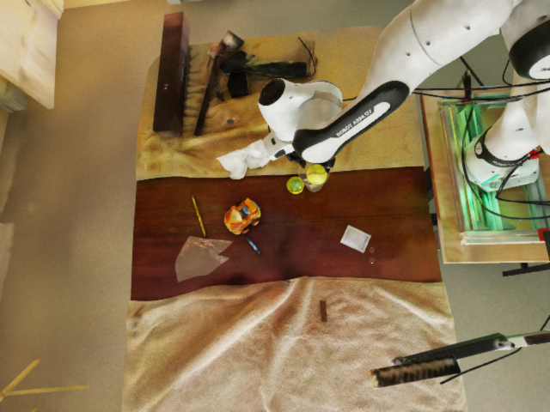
The white napkin at (243, 159) and the clear plastic bag at (195, 253) are 35.9 cm apart.
The distance from the camera to the orange toy car at (238, 221) is 107.5 cm.
The range offset of the surface at (334, 25) beyond the long dark box at (167, 129) is 104.6 cm.
The picture puts the clear plastic bag at (195, 253) at a depth of 107.6 cm.
Of the white napkin at (243, 159) and the surface at (506, 395), the more distant from the viewpoint is the surface at (506, 395).
